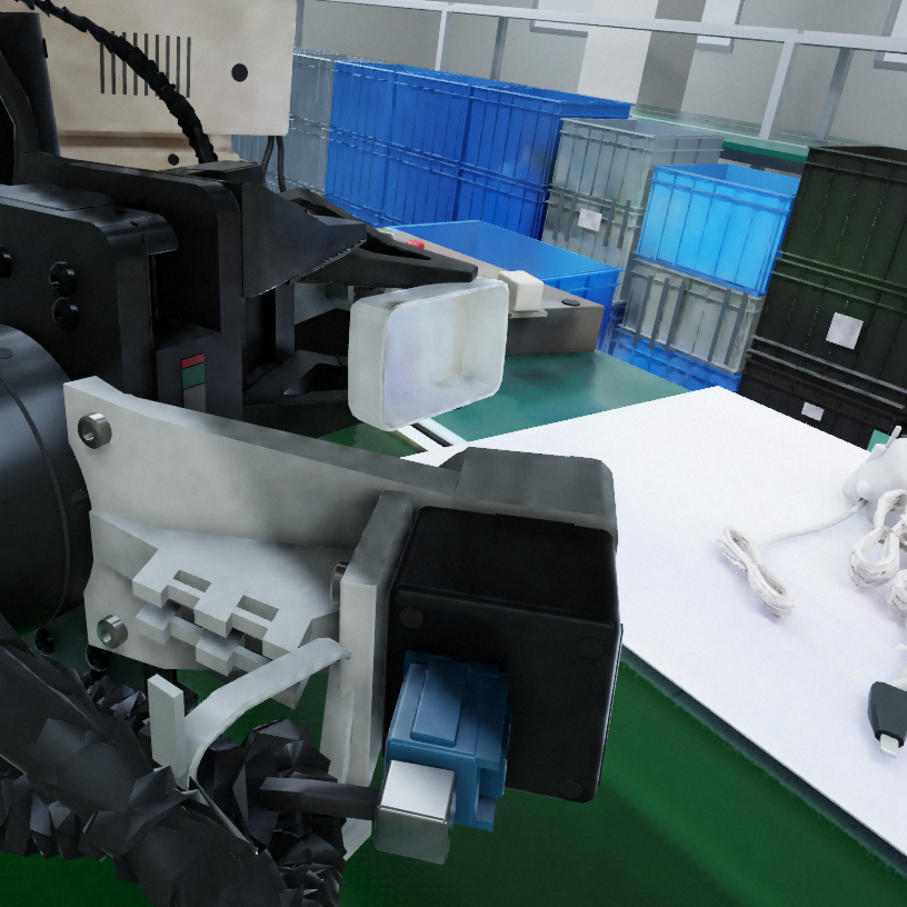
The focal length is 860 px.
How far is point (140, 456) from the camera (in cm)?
13.6
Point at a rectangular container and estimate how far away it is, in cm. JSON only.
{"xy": [430, 327], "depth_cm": 28.0}
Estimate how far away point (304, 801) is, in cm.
8.9
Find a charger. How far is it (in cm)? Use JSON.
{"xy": [884, 723], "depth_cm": 41.9}
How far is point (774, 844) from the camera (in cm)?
37.0
